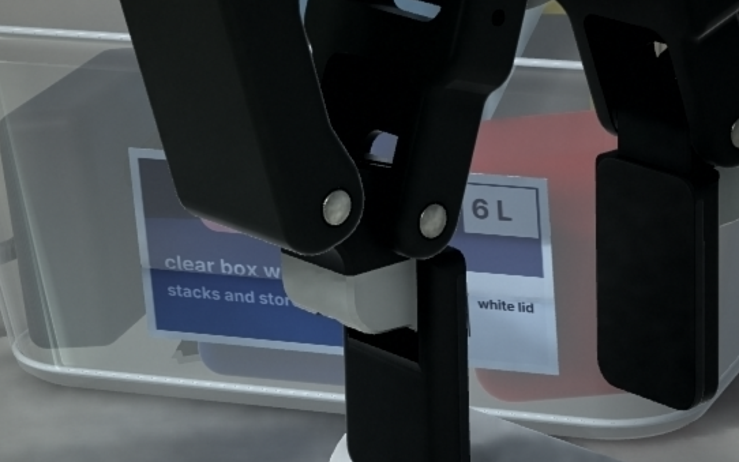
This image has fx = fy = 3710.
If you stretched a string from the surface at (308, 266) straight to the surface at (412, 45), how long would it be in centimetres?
3.5 cm
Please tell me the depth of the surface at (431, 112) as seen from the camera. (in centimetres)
51.7 cm
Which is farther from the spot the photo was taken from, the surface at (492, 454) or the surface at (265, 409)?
The surface at (265, 409)
